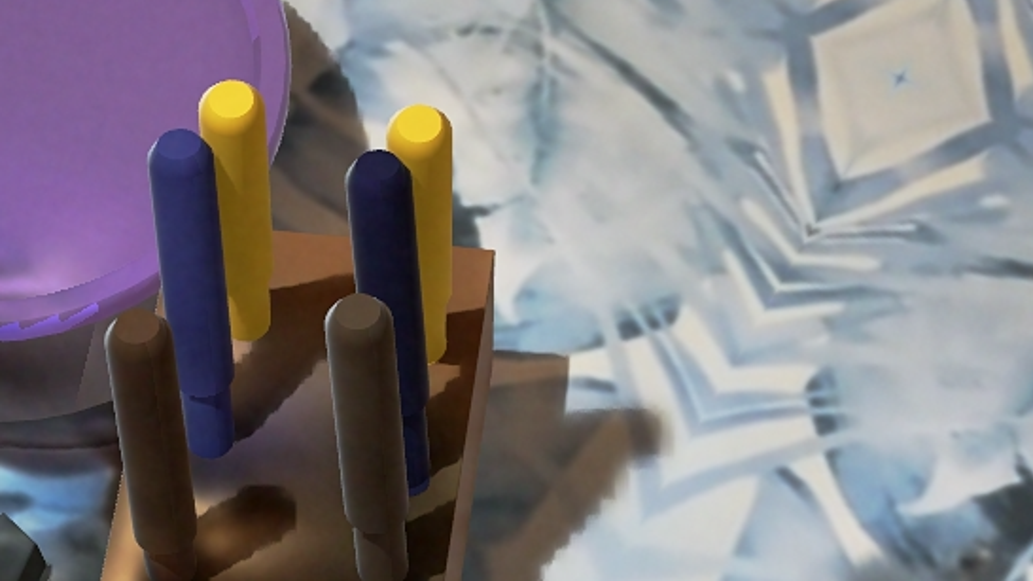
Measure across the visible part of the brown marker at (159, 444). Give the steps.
Real span: about 1.5 cm
Edges: (121, 450), (187, 441)
Span in the image = sqrt((187 - 121)^2 + (450 - 441)^2) = 67 px
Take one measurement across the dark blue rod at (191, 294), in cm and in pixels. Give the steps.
Real span: about 1.5 cm
Edges: (162, 297), (226, 291)
Span in the image = sqrt((226 - 162)^2 + (297 - 291)^2) = 64 px
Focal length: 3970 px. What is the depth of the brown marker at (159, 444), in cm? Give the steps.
Distance from the camera = focal length * real span / span in the image = 3970 * 1.5 / 67 = 88.9 cm
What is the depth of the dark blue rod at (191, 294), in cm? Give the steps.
Distance from the camera = focal length * real span / span in the image = 3970 * 1.5 / 64 = 93.0 cm
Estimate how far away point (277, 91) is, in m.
1.003
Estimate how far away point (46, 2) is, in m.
1.019
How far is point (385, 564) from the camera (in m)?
0.930
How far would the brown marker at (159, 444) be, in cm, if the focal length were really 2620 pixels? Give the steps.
Distance from the camera = focal length * real span / span in the image = 2620 * 1.5 / 67 = 58.7 cm
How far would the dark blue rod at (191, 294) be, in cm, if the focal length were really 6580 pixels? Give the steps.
Distance from the camera = focal length * real span / span in the image = 6580 * 1.5 / 64 = 154.2 cm
